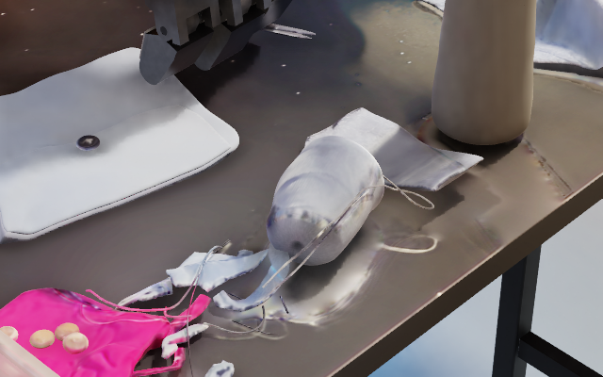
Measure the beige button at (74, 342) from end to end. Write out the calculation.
Real size ≈ 1.1 cm
Edge pixels: (66, 351), (83, 334)
Size in the image = √((83 - 66)² + (351 - 334)²) = 24 px
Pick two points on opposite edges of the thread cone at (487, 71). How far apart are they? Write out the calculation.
Real size ≈ 5.0 cm
Edge pixels: (435, 69), (533, 73)
Size in the image = √((533 - 435)² + (73 - 69)²) = 98 px
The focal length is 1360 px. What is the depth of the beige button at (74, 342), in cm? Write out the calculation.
Depth = focal length × real size / size in the image = 1360 × 1.1 / 24 = 62.3 cm
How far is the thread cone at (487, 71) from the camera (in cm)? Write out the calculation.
Depth = focal length × real size / size in the image = 1360 × 5.0 / 98 = 69.4 cm
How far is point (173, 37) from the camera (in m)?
0.70
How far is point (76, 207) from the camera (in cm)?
67.4
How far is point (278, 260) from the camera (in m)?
0.63
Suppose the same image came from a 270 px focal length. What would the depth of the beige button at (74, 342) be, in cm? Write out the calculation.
Depth = focal length × real size / size in the image = 270 × 1.1 / 24 = 12.4 cm
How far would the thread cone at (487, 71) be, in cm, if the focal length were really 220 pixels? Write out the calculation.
Depth = focal length × real size / size in the image = 220 × 5.0 / 98 = 11.2 cm
